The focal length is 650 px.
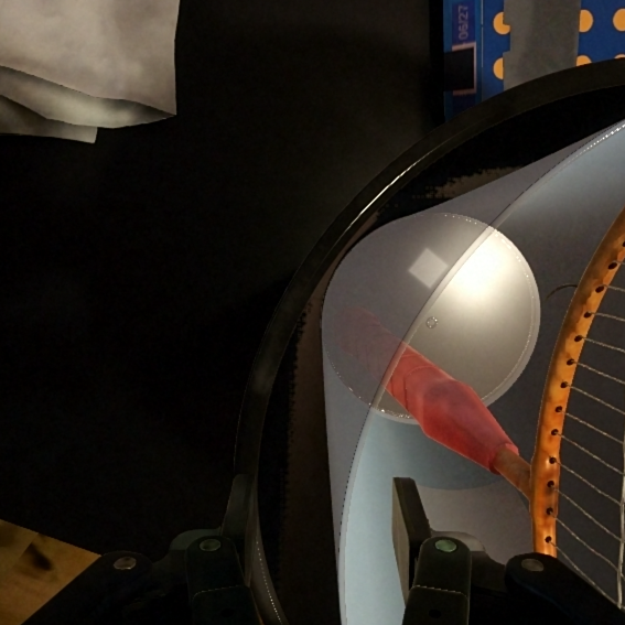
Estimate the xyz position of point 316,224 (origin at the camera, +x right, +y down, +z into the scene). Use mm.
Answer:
(3, -63, 471)

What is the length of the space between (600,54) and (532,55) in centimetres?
4.6

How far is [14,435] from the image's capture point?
1.580 ft

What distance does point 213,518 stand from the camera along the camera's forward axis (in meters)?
0.51

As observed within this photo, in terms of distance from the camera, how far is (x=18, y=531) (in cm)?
118.7

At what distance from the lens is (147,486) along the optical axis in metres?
0.50

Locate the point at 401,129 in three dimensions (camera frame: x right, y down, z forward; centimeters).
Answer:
(6.3, -12.9, 46.4)

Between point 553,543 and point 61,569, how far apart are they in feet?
4.35

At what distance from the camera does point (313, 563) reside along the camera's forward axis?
0.913 feet

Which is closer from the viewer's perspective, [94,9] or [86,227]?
[94,9]

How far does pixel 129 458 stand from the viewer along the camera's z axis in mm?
493

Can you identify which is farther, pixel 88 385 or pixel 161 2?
pixel 88 385

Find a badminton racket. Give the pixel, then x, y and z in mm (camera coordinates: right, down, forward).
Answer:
[441,409], at (54, 41, 272)

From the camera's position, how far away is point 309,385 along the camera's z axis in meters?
0.38

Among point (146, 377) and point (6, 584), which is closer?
point (146, 377)

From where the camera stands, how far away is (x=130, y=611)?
0.14 meters

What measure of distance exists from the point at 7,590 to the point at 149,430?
1.07 meters

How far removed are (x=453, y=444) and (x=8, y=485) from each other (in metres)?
0.37
